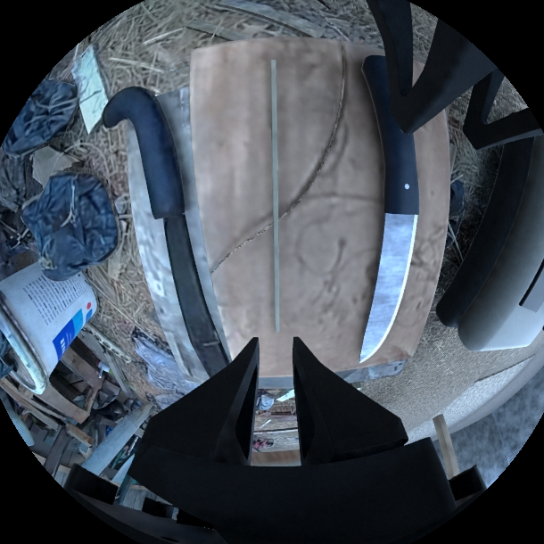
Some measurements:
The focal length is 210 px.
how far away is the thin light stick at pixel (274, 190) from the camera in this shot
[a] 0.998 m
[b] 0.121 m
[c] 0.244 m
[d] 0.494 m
[b]

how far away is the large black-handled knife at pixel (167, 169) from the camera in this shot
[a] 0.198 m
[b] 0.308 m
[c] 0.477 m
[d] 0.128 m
[d]

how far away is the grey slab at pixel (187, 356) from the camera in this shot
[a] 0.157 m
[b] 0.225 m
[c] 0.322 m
[b]

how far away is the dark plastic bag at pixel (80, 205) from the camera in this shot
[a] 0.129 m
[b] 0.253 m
[b]

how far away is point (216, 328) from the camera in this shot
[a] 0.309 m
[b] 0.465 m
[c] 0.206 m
[c]

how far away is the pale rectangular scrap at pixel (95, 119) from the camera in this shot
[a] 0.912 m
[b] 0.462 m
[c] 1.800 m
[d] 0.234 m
[d]

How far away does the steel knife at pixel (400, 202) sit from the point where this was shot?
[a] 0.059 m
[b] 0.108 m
[b]

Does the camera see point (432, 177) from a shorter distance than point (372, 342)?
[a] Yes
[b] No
[a]

